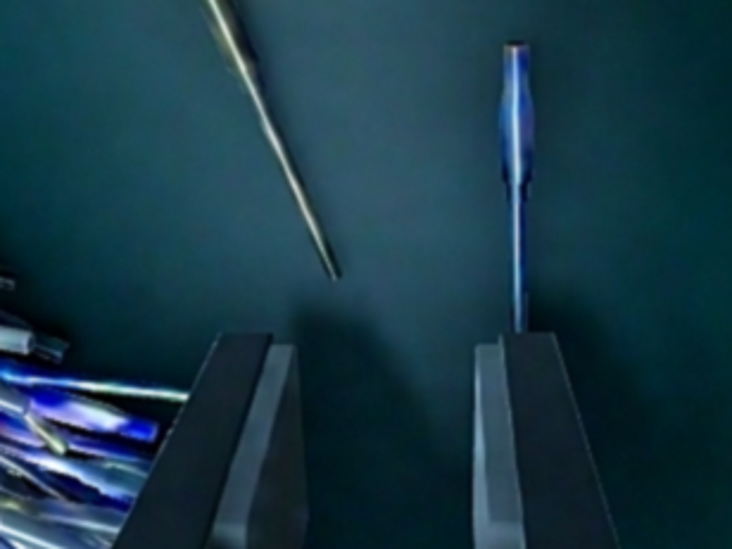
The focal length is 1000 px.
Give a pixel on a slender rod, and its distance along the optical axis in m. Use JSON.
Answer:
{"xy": [521, 165], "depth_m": 0.134}

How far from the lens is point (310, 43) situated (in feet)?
0.437

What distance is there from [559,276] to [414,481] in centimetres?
4.3

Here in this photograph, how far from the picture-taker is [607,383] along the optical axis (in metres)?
0.152

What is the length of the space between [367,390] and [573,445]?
5.9 centimetres

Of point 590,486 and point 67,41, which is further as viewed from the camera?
point 67,41

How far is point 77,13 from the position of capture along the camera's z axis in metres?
0.134

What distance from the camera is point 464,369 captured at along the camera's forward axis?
15.2 cm

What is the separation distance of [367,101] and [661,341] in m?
0.057

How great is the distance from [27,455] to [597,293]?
87mm

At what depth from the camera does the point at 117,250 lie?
0.148 metres

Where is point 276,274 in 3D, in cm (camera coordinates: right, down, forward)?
(-1.3, 0.0, 14.8)

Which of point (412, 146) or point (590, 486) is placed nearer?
point (590, 486)

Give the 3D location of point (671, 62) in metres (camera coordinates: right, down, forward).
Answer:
(0.040, -0.028, 0.131)

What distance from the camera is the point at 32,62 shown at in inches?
5.39

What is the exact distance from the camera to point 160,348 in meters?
0.154

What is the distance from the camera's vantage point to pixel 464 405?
0.155m

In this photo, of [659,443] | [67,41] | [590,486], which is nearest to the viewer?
[590,486]
